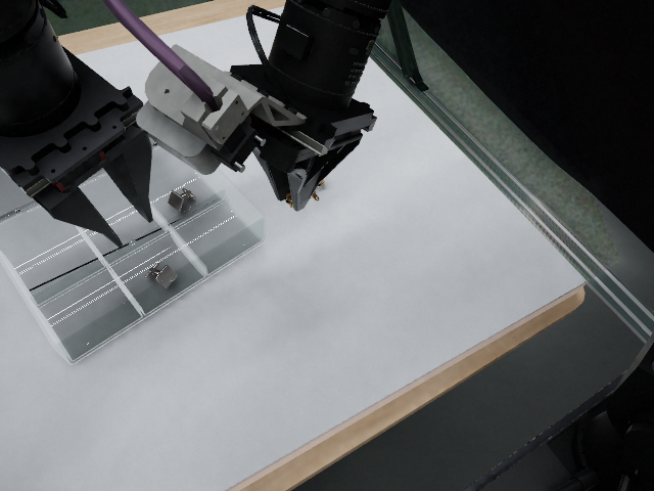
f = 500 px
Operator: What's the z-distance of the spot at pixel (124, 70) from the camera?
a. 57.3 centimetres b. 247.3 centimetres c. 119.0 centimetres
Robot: a
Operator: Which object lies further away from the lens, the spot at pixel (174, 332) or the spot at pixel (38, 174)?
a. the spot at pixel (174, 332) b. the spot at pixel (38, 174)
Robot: a
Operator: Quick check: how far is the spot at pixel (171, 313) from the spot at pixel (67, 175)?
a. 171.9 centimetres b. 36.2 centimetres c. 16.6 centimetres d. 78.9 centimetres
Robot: c
